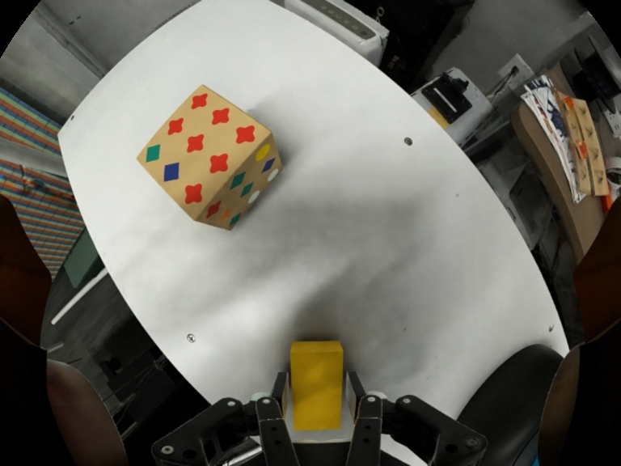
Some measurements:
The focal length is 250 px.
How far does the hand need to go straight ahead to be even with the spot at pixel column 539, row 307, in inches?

Around 0.2 inches.

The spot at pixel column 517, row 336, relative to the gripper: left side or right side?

Right.

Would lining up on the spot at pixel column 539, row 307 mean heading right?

Yep.

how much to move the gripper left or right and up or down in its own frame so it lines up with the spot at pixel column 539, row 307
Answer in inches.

Right by 8.9 inches and up by 1.3 inches.

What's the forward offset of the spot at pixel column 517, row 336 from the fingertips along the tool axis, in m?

Around 0.005 metres.

